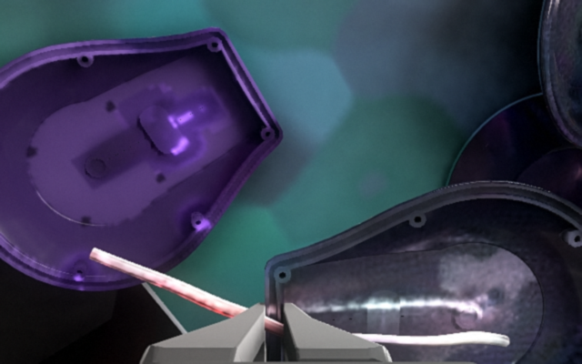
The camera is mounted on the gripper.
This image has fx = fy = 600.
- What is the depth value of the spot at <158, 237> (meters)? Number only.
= 0.247
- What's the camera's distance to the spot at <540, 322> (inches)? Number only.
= 8.2
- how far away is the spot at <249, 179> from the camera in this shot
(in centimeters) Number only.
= 25.5
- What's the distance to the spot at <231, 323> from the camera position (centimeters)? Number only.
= 15.4
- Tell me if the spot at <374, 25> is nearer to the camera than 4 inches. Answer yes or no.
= no
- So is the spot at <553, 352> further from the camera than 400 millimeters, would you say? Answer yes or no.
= no
